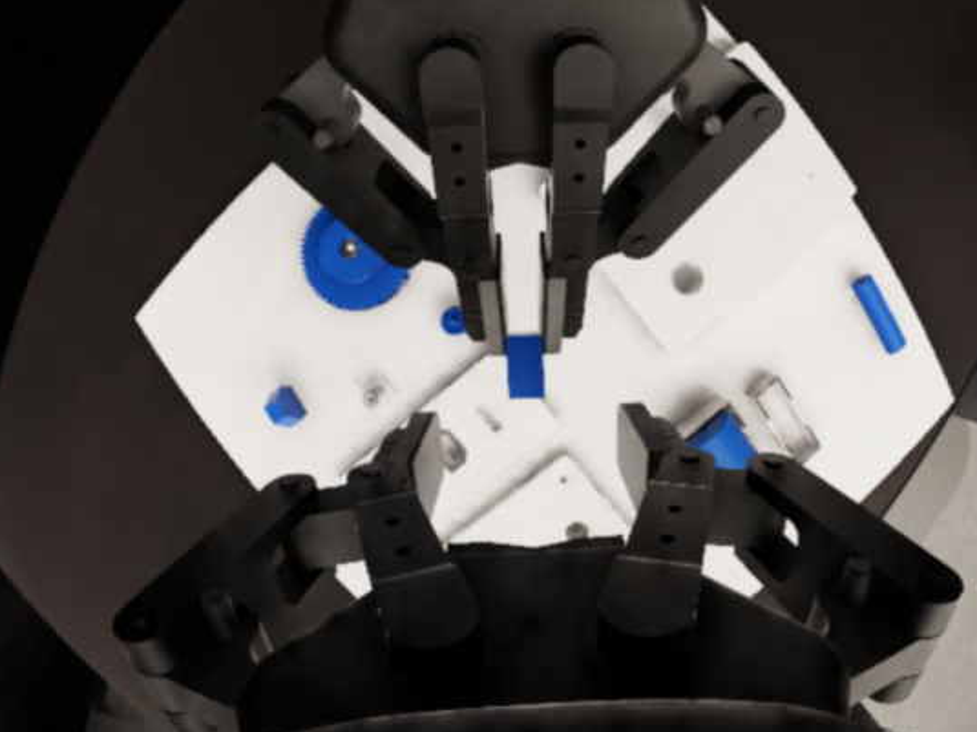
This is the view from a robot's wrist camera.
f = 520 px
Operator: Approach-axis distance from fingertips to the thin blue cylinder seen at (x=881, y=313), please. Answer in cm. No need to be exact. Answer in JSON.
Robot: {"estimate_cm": 11}
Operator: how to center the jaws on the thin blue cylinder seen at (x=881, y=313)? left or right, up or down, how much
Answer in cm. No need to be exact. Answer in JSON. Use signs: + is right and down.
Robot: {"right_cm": 21, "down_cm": -2}
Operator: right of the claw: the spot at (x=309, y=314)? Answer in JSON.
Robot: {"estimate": false}
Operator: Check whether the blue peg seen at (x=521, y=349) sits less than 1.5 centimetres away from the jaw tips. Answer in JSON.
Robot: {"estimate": false}
